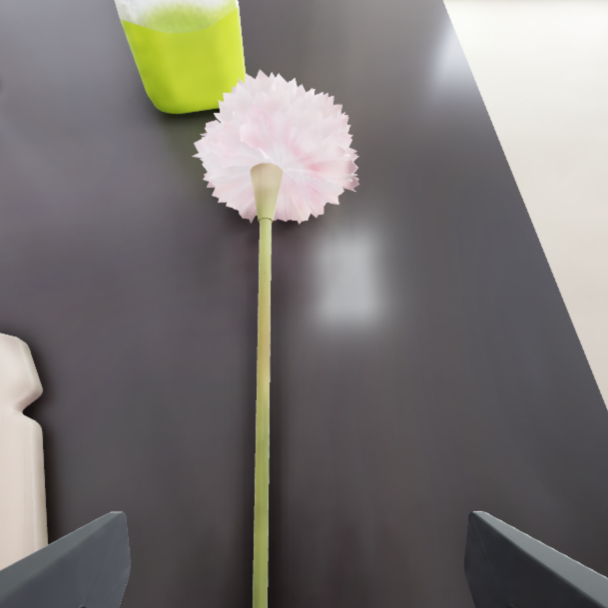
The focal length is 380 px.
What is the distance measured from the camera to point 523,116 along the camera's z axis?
147.9 centimetres

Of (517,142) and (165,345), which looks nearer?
(165,345)

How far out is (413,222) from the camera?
0.200m

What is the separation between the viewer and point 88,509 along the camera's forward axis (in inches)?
5.12

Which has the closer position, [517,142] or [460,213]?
[460,213]

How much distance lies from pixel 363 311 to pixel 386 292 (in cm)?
1.6

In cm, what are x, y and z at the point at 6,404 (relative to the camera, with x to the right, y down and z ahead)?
(-11.2, 3.8, 14.0)

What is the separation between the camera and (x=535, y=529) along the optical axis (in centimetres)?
13.0

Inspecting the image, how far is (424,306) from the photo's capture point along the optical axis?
0.571 ft

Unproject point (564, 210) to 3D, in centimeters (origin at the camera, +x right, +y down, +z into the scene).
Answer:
(84.4, -30.3, 123.5)

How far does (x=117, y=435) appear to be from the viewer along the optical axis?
0.143 metres

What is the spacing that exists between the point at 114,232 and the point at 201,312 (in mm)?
69

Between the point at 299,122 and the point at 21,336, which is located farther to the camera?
the point at 21,336

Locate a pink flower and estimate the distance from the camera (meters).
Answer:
[298,144], 0.145 meters

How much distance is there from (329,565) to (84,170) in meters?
0.230

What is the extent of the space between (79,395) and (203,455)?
0.188 ft

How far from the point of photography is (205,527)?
5.04 inches

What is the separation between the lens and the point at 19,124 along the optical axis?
0.766ft
